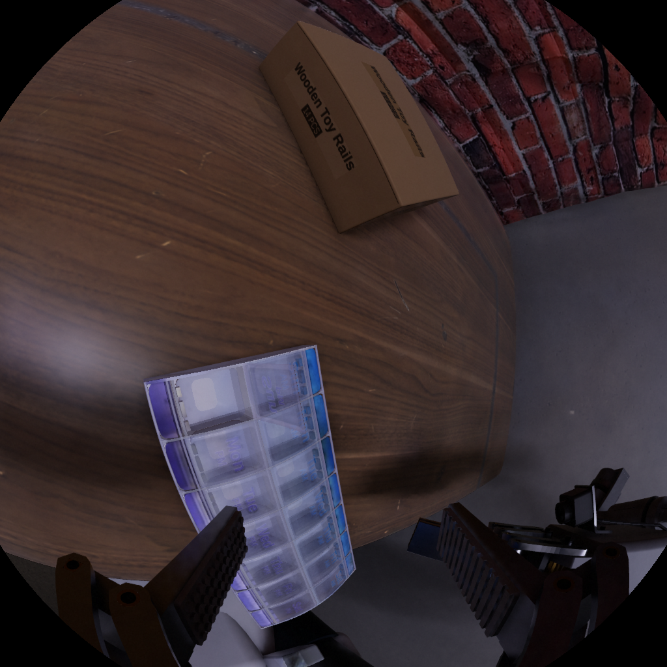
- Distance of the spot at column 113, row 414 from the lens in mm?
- about 110 mm
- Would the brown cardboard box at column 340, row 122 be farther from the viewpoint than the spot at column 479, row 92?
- nope
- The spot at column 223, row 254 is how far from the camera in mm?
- about 159 mm
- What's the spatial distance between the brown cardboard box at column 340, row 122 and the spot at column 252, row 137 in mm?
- about 71 mm
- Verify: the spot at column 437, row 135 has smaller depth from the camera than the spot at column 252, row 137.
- nope
